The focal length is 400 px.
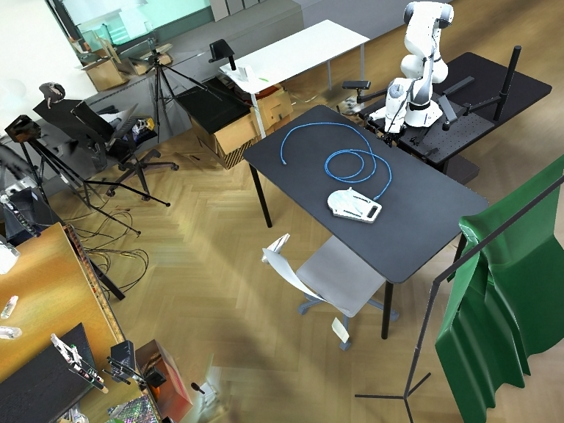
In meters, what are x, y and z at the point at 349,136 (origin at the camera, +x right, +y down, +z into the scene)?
(0.423, -0.464, 2.469)

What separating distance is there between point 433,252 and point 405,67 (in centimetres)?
101.0

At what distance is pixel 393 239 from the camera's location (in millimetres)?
1938

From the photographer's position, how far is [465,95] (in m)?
2.528

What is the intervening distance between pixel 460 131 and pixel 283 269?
51.97 inches

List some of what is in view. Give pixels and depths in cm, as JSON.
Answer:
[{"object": "gray chair", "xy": [347, 272], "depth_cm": 221.1}, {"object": "pale green slab", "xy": [337, 203], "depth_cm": 211.2}]

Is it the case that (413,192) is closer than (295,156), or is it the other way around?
(413,192)

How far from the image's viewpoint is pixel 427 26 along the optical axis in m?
1.722

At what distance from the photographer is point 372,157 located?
2.313 m

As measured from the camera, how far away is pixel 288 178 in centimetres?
232.7

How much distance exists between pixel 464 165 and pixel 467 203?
1.158 metres

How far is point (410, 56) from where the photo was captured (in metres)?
2.125

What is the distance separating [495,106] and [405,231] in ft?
3.666

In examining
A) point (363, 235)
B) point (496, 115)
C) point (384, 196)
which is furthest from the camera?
point (496, 115)

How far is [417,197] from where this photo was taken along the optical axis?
208.1 cm

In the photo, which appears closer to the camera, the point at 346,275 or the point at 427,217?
the point at 427,217

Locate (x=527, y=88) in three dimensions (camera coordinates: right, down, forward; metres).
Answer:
(1.532, -0.767, 2.475)

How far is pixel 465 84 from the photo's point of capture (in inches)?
101.40
